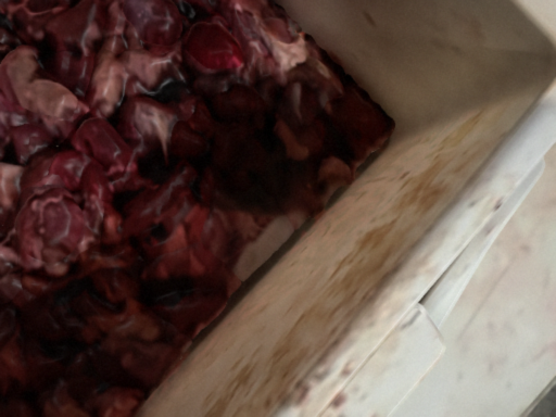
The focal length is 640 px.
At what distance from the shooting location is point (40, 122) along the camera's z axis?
31.1 centimetres

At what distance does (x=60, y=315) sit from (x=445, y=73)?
21.0 cm

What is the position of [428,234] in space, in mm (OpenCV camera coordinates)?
(47, 8, 199)

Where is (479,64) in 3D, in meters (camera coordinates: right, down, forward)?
(0.078, -0.056, 0.249)

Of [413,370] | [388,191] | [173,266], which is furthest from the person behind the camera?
[173,266]

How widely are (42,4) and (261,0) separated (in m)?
0.11

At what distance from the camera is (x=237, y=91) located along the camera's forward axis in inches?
12.55

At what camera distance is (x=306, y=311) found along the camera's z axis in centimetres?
24.2

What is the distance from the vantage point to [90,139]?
30.5 cm

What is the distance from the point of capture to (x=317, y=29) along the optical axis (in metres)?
0.34

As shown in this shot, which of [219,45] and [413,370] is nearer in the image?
[413,370]

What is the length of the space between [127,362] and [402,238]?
18.0 cm

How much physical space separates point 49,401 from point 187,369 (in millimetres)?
68

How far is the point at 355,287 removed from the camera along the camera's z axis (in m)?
0.22

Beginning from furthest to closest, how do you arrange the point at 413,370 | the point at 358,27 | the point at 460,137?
the point at 358,27 → the point at 460,137 → the point at 413,370

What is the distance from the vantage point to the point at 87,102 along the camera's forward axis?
0.32 m

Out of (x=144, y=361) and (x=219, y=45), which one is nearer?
(x=219, y=45)

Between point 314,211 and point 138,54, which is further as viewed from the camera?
point 314,211

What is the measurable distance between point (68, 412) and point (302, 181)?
16.6 centimetres

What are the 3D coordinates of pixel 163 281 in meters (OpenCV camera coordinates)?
(-0.058, 0.037, 0.328)

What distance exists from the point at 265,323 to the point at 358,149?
124mm

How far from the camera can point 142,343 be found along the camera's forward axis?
0.33 meters

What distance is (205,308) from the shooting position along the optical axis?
1.124 ft
